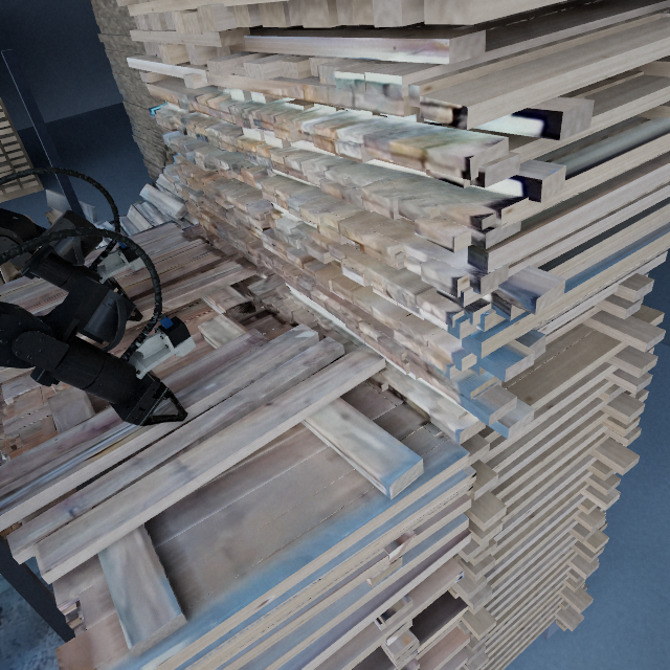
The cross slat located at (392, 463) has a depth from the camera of 26.0 inches.
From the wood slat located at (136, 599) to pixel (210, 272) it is 27.1 inches.
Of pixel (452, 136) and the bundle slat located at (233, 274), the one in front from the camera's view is pixel (452, 136).
